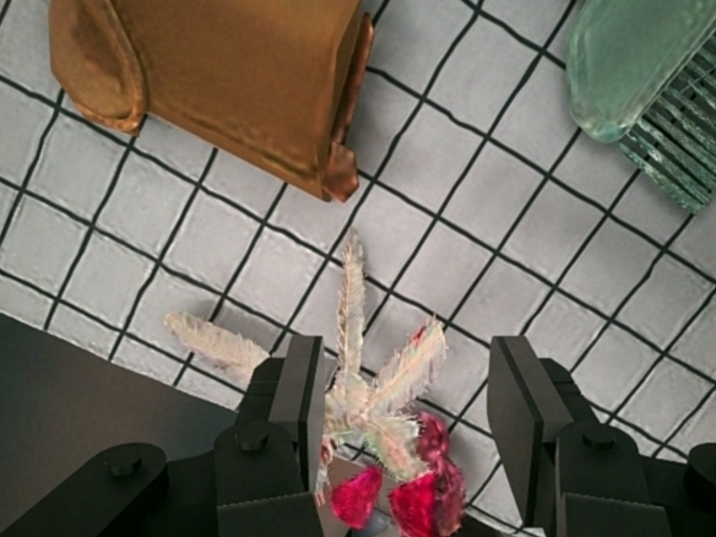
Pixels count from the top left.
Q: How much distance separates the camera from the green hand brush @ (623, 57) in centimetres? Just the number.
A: 31.3
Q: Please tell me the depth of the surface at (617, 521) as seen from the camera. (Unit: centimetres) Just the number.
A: 8.1
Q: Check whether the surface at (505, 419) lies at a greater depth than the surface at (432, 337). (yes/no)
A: No
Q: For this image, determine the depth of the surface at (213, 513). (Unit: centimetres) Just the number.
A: 10.1
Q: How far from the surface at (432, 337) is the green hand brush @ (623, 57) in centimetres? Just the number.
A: 16.3
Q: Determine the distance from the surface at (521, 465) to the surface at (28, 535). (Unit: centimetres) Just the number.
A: 8.0
